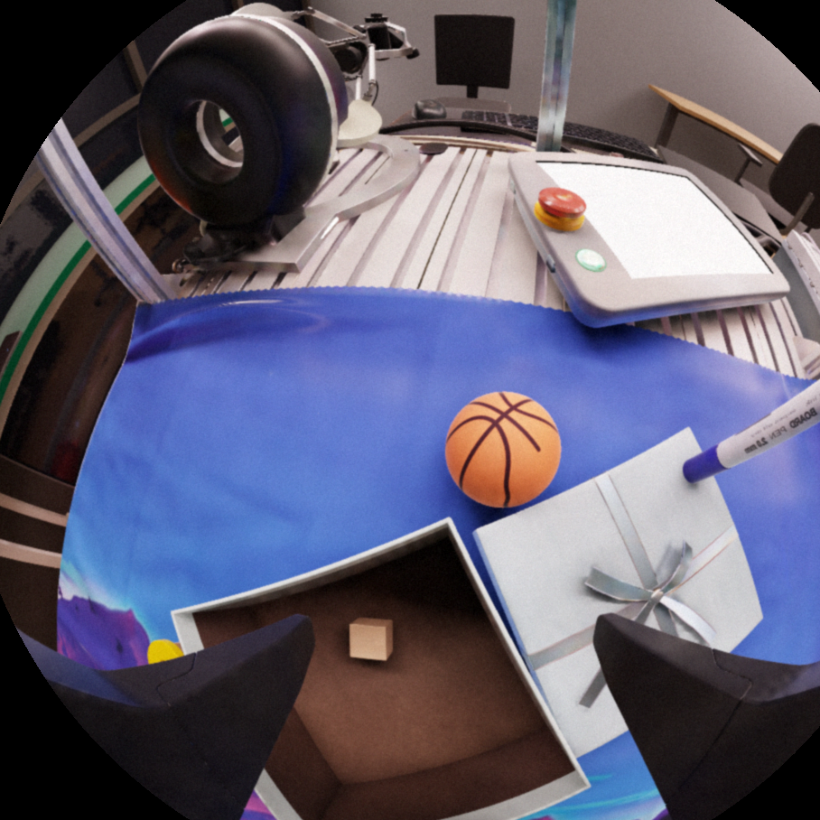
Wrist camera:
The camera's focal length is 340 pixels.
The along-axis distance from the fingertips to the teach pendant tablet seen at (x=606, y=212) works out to 172 millimetres.
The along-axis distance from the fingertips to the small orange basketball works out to 71 millimetres.
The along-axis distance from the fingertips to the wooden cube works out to 70 millimetres.
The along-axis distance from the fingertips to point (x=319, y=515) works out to 116 millimetres.
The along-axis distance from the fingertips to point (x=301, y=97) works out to 75 millimetres.
